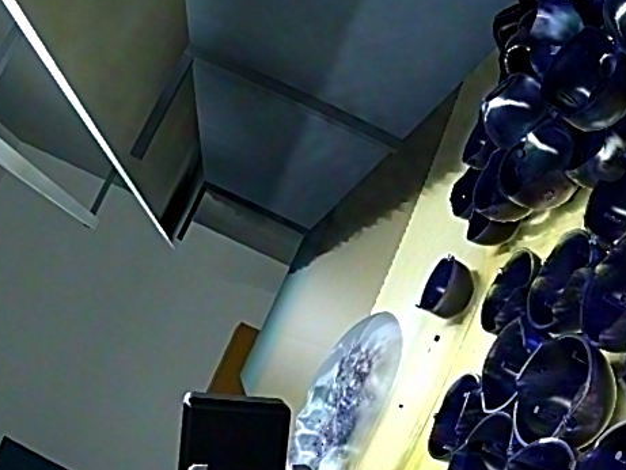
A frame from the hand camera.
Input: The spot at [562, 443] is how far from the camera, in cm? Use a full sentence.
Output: The estimated depth of the spot at [562, 443] from the camera is 26.1 centimetres.
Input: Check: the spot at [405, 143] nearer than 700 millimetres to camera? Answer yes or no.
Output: No
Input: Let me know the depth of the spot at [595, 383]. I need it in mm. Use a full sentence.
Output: The range from the camera to the spot at [595, 383] is 266 millimetres.
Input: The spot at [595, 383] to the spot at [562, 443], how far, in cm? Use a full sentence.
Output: The segment joining the spot at [595, 383] and the spot at [562, 443] has a length of 3.3 centimetres.
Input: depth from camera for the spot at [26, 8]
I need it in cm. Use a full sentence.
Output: The distance between the lens and the spot at [26, 8] is 55.7 centimetres.
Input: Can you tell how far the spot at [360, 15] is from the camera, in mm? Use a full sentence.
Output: From where the picture was taken, the spot at [360, 15] is about 940 millimetres away.
